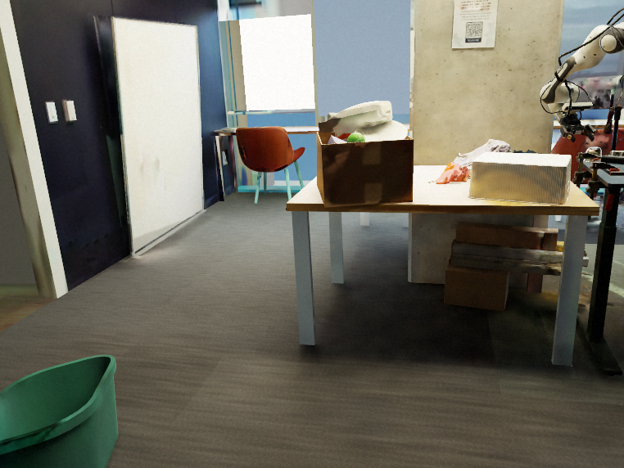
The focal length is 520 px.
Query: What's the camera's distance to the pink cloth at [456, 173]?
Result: 251 centimeters
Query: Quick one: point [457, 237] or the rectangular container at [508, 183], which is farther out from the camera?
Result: point [457, 237]
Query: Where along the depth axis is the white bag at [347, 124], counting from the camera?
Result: 232 centimeters
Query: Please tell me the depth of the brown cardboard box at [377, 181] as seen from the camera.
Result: 216 centimeters
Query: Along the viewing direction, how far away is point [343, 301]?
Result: 302 centimeters
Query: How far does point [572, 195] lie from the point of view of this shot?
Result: 219 centimeters
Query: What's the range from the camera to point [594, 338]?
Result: 242 centimeters
